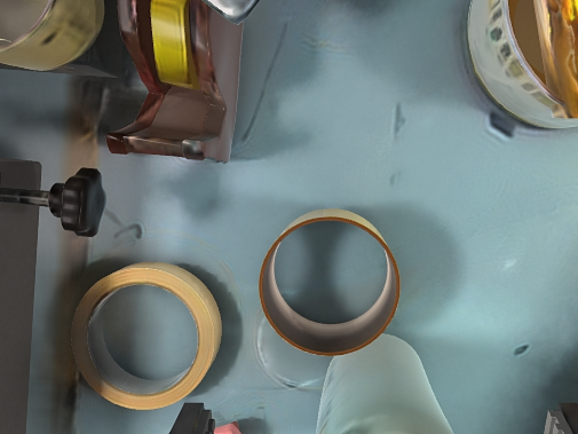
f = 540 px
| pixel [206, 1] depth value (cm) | 28.1 |
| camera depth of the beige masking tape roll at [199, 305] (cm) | 37.9 |
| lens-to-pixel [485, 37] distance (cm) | 31.4 |
